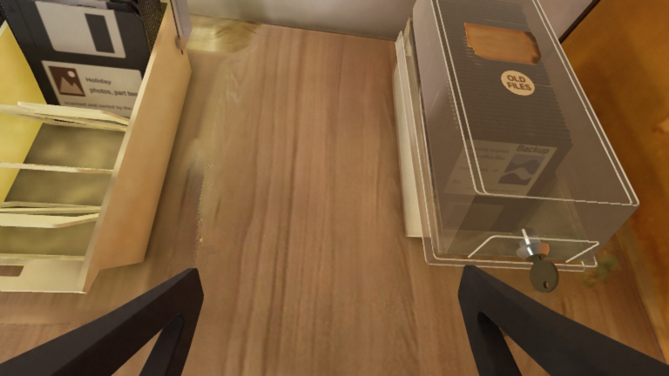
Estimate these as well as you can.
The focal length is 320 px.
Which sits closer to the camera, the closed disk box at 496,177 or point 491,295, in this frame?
point 491,295

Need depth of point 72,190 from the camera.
~0.259 m

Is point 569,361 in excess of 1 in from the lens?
yes

